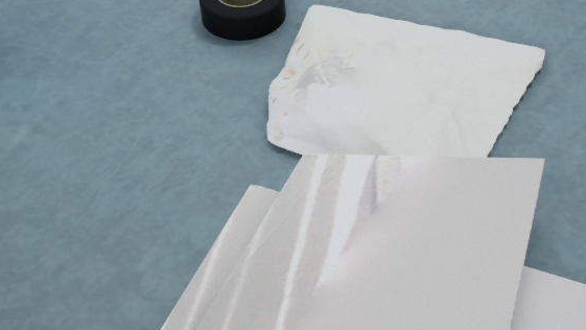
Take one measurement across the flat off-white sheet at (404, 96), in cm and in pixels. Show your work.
True span: about 15.0 cm
Edge pixels: (279, 73), (509, 116)
Span in the image = sqrt((509 - 279)^2 + (116 - 73)^2) = 234 px
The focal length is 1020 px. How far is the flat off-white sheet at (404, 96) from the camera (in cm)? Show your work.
Distance from the camera = focal length * true span / span in the image = 1020 * 15.0 / 234 = 65.4 cm
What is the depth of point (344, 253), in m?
0.481
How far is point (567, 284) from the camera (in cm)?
47.9
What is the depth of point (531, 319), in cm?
46.4
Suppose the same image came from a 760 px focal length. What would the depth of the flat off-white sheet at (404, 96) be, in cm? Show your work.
Distance from the camera = focal length * true span / span in the image = 760 * 15.0 / 234 = 48.7 cm
